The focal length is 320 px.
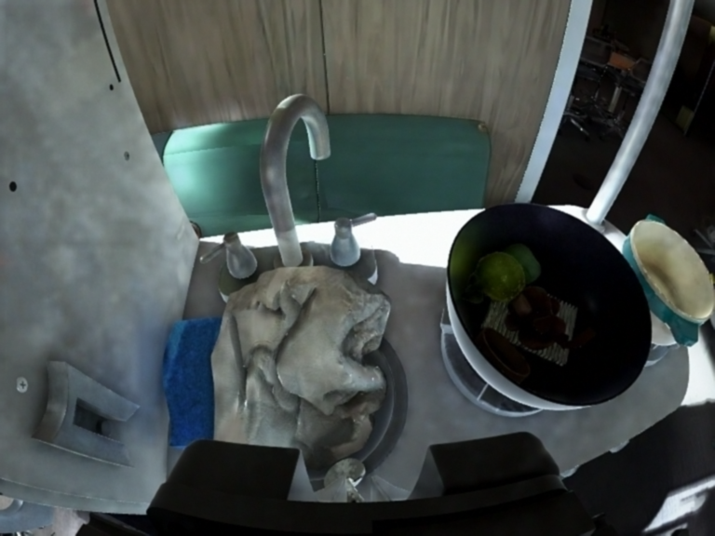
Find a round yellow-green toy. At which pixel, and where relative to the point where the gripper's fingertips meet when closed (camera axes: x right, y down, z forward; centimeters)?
(494, 279), offset (10.5, -9.4, 9.9)

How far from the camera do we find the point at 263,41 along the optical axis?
1.081 m

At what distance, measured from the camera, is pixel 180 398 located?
220 mm

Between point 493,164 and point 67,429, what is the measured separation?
1.747 meters

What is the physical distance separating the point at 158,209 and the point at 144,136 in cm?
7.1

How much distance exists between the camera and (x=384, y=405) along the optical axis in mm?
263

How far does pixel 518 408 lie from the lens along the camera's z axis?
0.716 feet

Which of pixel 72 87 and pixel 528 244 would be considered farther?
pixel 528 244

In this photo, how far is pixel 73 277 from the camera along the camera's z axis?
0.143 meters

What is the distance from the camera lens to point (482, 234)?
9.98 inches

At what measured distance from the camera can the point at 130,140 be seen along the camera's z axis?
20.9 cm

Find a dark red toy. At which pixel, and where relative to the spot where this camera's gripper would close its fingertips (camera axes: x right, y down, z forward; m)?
(530,320), offset (0.125, -0.065, 0.078)

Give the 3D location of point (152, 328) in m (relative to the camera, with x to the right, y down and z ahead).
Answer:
(-0.172, 0.050, 0.232)

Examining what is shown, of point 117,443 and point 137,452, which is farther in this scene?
point 137,452

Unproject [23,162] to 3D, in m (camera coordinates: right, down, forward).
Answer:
(-0.176, -0.056, 0.099)

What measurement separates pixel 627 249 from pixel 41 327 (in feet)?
1.445

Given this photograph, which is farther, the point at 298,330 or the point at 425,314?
the point at 425,314

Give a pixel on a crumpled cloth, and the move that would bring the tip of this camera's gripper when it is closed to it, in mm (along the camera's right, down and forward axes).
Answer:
(295,341), offset (-45, -50, 95)

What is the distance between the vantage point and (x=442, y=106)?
1292mm

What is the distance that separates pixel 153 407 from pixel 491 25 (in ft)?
4.879
